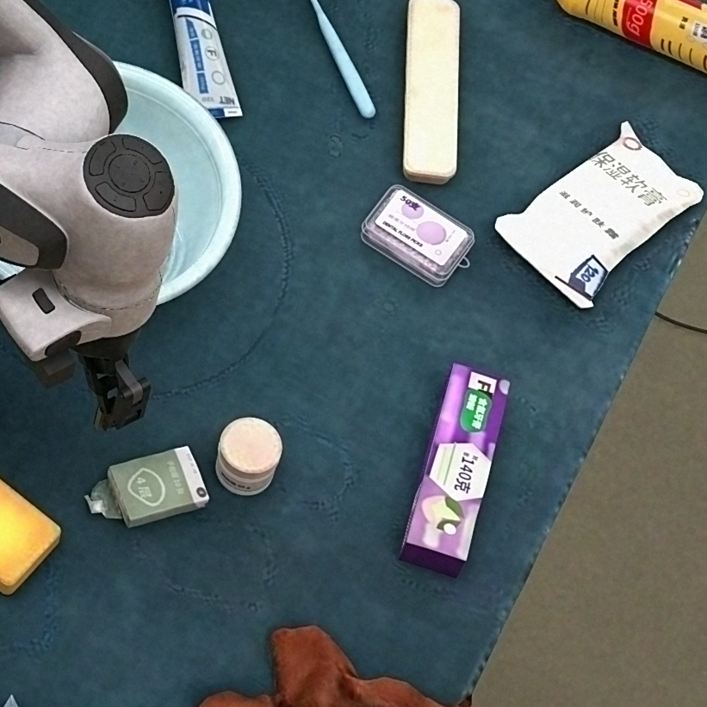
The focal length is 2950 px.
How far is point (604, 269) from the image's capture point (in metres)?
2.79

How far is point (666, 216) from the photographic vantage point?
2832 mm

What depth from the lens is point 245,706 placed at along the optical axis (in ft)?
8.25

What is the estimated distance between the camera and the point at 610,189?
2821mm

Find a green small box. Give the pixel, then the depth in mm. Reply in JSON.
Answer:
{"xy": [167, 493], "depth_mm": 2595}

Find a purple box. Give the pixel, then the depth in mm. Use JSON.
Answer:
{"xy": [464, 486], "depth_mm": 2629}

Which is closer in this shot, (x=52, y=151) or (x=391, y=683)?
(x=52, y=151)

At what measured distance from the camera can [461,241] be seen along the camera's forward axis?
2.77m

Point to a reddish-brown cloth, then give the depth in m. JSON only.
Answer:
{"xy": [308, 696], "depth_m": 2.520}

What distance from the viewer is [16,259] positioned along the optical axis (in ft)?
7.31

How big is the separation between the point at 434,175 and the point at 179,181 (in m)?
0.25

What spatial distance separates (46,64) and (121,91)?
0.07 meters

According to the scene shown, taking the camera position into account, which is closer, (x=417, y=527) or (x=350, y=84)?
(x=417, y=527)

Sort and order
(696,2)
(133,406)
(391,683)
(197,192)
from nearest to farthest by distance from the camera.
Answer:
1. (133,406)
2. (391,683)
3. (197,192)
4. (696,2)

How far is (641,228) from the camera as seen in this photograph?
9.228 ft

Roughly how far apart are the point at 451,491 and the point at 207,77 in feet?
1.58

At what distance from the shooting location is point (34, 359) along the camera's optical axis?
227.7 centimetres

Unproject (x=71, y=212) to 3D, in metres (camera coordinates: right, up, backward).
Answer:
(-0.208, 0.105, -2.181)

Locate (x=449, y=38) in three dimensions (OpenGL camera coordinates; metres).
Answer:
(0.093, 0.308, -2.876)

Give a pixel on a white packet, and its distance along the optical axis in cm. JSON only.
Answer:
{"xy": [617, 217], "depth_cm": 280.5}
